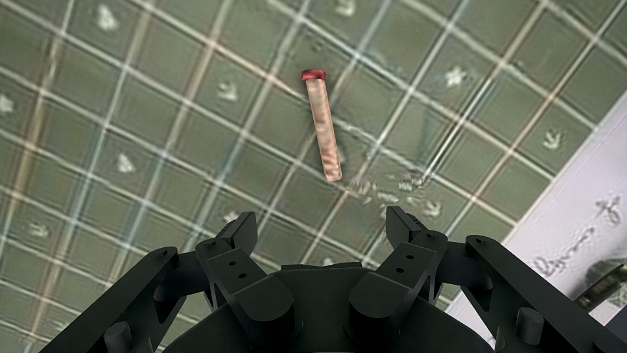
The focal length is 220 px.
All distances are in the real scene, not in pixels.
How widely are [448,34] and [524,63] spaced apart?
0.064 m

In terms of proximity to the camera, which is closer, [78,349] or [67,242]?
[78,349]

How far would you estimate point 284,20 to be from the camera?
0.166m

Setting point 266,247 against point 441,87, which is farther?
point 266,247

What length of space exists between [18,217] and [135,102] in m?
0.155

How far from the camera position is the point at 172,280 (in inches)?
3.76

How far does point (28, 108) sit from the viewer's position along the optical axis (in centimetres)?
18.5

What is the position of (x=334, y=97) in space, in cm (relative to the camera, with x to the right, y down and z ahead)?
(1.7, -6.3, 17.7)

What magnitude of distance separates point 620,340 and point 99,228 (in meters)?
0.306

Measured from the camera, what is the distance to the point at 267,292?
6.0cm

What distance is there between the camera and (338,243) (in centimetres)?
20.5

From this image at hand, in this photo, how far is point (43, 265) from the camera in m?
0.216

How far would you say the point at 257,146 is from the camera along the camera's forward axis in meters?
0.187

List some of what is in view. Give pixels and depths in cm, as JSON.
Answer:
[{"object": "ladle", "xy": [618, 274], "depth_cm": 18.6}, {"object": "beige stick", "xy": [316, 92], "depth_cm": 16.1}]

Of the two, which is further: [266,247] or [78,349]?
[266,247]

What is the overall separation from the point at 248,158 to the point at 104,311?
0.439 ft

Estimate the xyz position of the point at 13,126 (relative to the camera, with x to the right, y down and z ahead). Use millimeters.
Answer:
(-242, -41, 188)

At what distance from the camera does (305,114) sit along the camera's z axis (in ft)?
0.591
